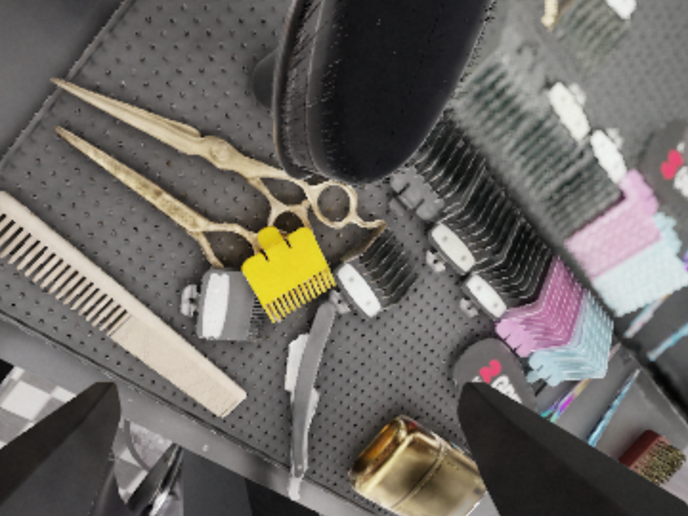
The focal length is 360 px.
- Could you estimate how much farther the spot at pixel (415, 457) is from the camera than the gold scissors at (113, 167)?
A: 79 millimetres B: 118 millimetres C: 53 millimetres D: 175 millimetres
- B
- Estimate the extra distance from the camera to the cream comb at (207, 387) compared with the black brush at (348, 56).
A: 133 millimetres B: 614 millimetres C: 286 millimetres
- A
- Which is further off, the black clipper guard at (490, 295) or the black rubber mat at (178, 257)?
A: the black rubber mat B: the black clipper guard
- B
- Relative to the camera, is the spot at pixel (213, 469) farther off than the spot at pixel (102, 274)?
A: No B: Yes
- B
- Which one is deeper in the image, the spot at pixel (687, 2) or the spot at pixel (539, 209)?
A: the spot at pixel (539, 209) B: the spot at pixel (687, 2)
- A
- From the camera's viewpoint, is the spot at pixel (465, 127) closer in than the spot at pixel (629, 402)?
A: Yes B: No
- A
